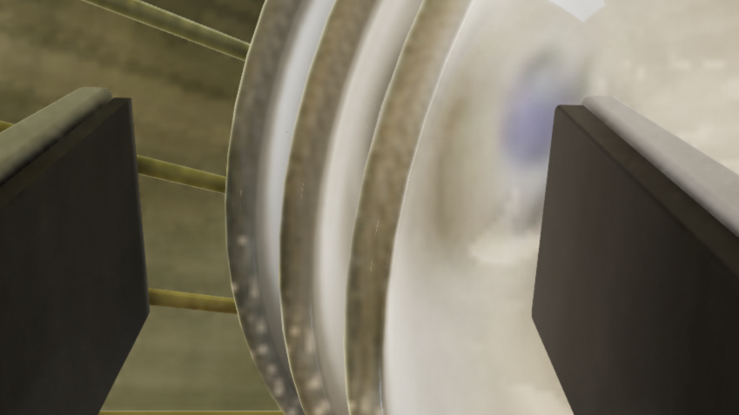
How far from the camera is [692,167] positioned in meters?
0.064

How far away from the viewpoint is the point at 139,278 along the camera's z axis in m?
0.092

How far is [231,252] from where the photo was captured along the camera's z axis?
0.081m

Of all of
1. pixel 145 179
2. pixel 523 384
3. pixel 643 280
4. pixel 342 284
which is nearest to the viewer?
pixel 643 280

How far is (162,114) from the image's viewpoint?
175mm

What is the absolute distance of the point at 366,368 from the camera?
0.063 meters

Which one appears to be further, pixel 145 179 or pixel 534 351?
pixel 145 179

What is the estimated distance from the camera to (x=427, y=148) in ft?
0.315

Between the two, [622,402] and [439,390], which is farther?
[439,390]

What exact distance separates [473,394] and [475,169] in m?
0.031

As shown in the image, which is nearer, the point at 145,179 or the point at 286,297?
the point at 286,297

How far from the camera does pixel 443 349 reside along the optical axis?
4.02 inches

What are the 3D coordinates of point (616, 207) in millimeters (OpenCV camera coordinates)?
(22, 0, 68)

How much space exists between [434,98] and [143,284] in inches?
1.67

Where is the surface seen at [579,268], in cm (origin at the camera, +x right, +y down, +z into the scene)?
(2.1, 0.6, 7.9)

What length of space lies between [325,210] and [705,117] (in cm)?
7.8

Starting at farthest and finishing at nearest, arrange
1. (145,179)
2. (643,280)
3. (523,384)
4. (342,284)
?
(145,179) > (523,384) > (342,284) > (643,280)

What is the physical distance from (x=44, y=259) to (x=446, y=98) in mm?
52

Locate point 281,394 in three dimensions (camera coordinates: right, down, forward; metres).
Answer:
(-0.010, 0.022, 0.090)

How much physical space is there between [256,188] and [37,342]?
0.026m

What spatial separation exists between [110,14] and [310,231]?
11.2cm

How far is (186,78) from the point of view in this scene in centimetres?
17.6

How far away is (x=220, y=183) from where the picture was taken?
11.6 centimetres
